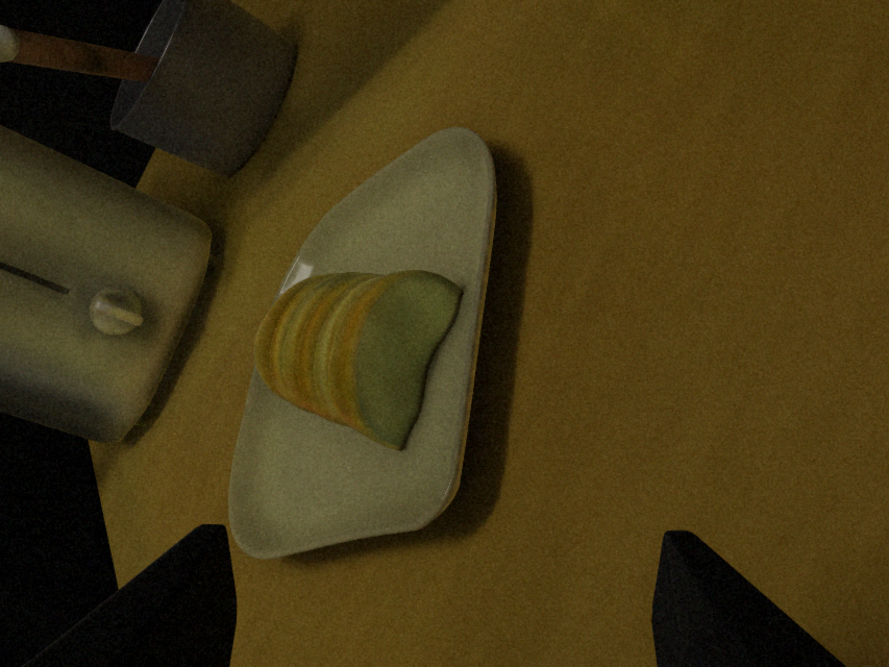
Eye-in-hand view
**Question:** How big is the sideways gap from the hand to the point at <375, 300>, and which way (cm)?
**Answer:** 2 left

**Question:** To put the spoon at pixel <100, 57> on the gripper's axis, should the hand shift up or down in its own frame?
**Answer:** down

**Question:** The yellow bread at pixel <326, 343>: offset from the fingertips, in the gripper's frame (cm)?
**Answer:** 4 left / 7 down / 17 forward

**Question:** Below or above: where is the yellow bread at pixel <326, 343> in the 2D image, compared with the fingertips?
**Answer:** above

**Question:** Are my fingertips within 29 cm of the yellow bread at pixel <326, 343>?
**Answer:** yes

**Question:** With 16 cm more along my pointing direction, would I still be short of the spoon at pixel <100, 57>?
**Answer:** yes

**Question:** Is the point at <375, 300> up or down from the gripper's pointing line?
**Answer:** down

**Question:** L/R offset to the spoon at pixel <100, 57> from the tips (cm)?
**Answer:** 17 left

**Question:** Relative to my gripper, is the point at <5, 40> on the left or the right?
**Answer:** left

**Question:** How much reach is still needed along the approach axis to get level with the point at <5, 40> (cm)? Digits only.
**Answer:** 33

